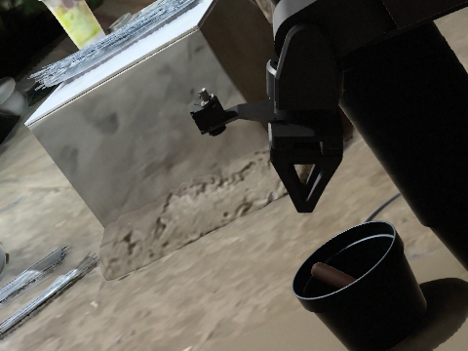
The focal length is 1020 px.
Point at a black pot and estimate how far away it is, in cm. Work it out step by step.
Pixel: (381, 305)
Endpoints: (320, 320), (408, 261)
Size in pixels = sqrt((408 - 320)**2 + (320 - 261)**2) = 106 px
Physical size ~ 12.3 cm
Distance = focal length * physical size / size in pixels = 1020 * 12.3 / 106 = 118.4 cm
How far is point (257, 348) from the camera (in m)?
1.375
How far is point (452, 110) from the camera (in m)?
1.123
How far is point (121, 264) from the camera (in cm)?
191.4
